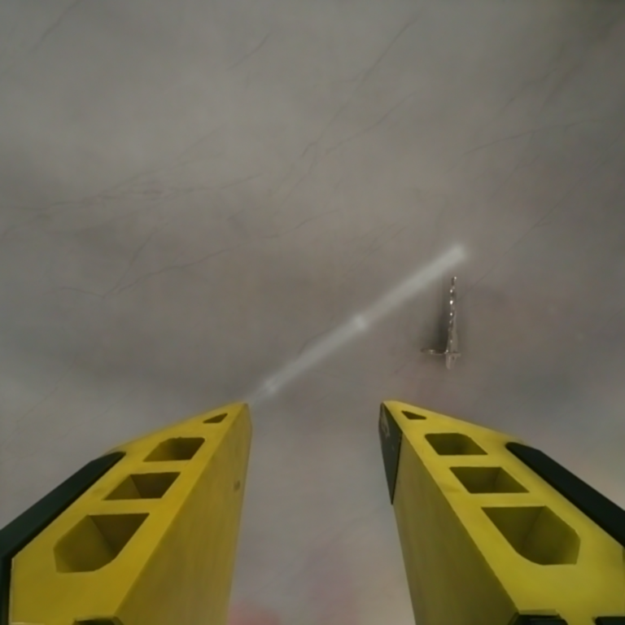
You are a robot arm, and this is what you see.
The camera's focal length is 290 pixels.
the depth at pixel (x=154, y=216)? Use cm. about 11.4 centimetres
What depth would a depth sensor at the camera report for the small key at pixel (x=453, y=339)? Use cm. about 14.2 centimetres
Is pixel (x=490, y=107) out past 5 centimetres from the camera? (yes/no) yes
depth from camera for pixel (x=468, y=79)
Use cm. about 11.1 centimetres
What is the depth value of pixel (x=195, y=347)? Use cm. about 13.7 centimetres
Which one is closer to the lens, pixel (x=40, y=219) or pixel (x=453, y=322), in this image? pixel (x=40, y=219)
